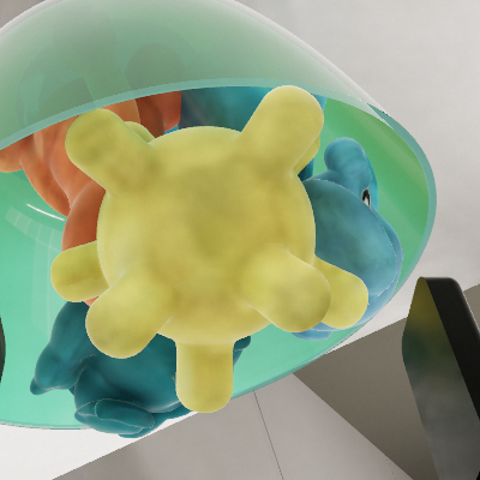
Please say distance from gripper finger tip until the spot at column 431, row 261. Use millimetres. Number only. 275
